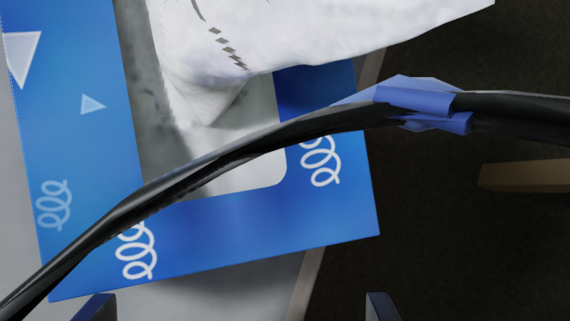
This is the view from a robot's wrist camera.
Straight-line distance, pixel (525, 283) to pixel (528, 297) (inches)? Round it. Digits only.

1

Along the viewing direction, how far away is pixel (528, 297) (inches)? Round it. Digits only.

48

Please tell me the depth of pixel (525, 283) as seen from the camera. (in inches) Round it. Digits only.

48

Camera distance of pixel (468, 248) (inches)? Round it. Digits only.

47

